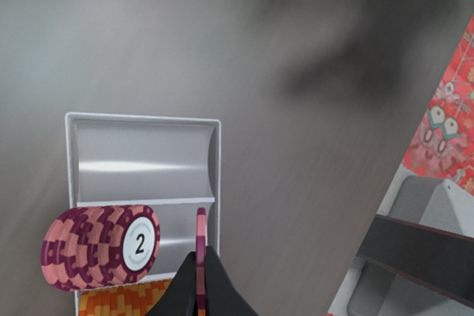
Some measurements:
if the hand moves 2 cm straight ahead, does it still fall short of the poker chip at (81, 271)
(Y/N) N
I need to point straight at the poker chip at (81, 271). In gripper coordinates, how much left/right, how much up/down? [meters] Left by 0.053 m, down by 0.013 m
